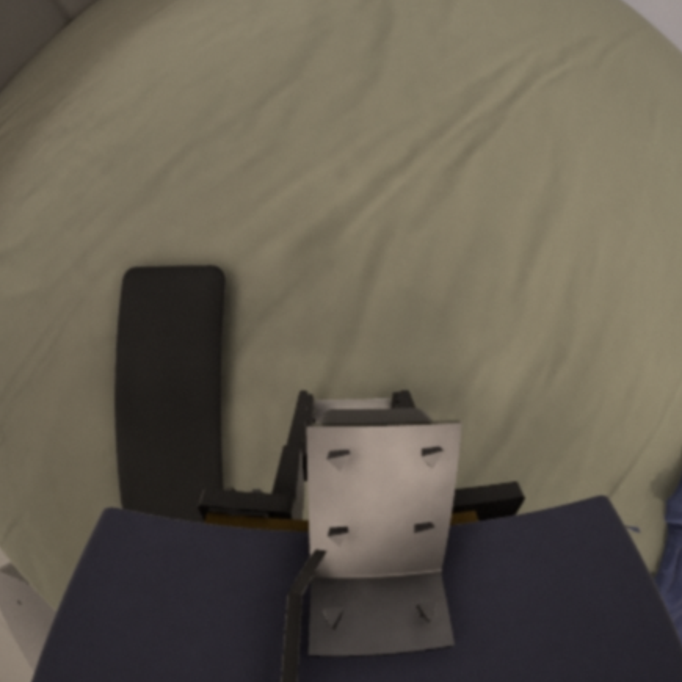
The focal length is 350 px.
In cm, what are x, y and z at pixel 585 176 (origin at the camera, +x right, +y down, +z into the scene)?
(19.5, -13.0, 20.7)

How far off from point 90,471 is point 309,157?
25.2 centimetres

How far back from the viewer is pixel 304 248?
195 millimetres

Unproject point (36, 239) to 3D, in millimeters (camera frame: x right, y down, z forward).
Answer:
(-240, -80, 193)

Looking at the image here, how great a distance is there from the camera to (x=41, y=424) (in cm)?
18.0

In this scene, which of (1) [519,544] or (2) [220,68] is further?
(2) [220,68]

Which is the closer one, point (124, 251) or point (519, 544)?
point (519, 544)

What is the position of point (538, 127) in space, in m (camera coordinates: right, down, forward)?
(0.158, -0.169, 0.210)

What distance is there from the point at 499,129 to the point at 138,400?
0.305 m

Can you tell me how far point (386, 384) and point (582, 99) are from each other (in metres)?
0.326

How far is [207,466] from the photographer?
173 millimetres

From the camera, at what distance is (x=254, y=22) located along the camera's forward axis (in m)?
0.216

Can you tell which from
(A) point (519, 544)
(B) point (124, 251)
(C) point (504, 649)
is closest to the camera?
(C) point (504, 649)

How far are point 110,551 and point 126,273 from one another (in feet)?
0.565

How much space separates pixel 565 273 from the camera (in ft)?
0.651

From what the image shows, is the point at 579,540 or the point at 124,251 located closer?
the point at 579,540

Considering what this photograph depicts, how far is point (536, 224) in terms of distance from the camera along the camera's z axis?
0.201 m

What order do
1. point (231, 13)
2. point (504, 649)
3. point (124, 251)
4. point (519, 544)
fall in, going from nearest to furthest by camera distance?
point (504, 649) < point (519, 544) < point (124, 251) < point (231, 13)

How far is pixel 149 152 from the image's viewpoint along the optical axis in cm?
20.0

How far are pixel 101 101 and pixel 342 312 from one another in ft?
0.959

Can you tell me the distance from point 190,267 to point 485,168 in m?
0.201

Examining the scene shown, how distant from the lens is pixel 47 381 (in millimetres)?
183

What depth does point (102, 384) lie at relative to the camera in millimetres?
184
